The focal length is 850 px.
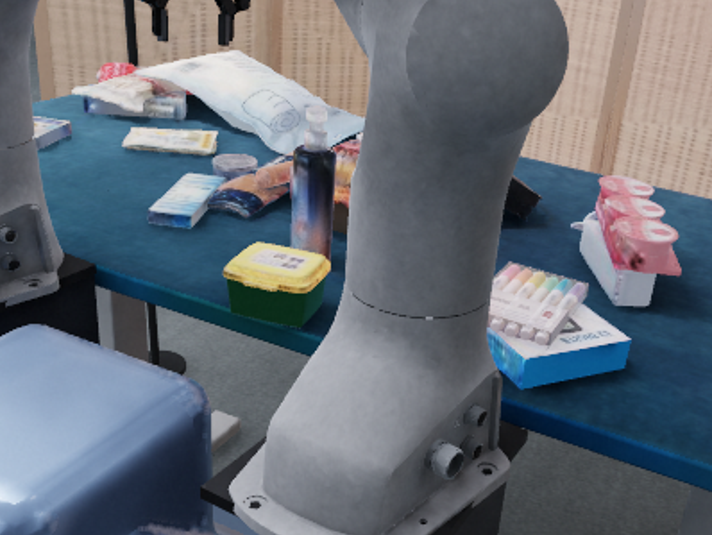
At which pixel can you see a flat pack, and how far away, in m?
[183,203], 1.086 m

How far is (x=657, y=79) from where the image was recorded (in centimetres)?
191.0

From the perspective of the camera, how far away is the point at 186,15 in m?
2.157

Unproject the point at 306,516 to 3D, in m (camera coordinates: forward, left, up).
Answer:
(0.587, 0.032, -0.170)

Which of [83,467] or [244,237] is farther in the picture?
[244,237]

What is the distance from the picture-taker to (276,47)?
216.2 centimetres

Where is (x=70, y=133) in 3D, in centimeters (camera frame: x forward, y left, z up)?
(135.0, 42.7, 20.3)

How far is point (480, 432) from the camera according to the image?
64.4 cm

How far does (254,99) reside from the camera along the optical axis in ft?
4.589

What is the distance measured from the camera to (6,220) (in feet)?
2.810

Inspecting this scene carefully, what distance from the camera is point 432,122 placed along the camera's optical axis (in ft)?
1.551

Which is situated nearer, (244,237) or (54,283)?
(54,283)

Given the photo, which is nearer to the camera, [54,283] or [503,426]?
[503,426]

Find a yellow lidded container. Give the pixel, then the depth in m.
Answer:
(297, 290), 0.823 m

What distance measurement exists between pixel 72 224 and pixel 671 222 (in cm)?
79.7

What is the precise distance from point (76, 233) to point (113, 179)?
0.182m

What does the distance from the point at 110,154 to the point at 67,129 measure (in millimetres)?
106

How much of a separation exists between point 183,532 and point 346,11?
435 millimetres

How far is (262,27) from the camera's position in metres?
2.142
